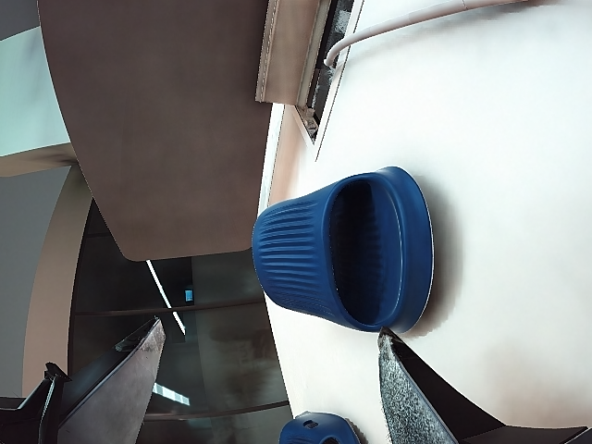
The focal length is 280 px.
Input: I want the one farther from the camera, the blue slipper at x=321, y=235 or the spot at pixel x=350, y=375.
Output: spot at pixel x=350, y=375
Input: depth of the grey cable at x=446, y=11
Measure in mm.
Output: 94
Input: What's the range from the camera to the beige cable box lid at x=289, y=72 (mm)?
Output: 320
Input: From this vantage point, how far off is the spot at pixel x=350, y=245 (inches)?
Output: 8.4
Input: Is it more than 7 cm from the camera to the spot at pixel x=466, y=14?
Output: Yes
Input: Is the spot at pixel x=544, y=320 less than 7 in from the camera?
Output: Yes
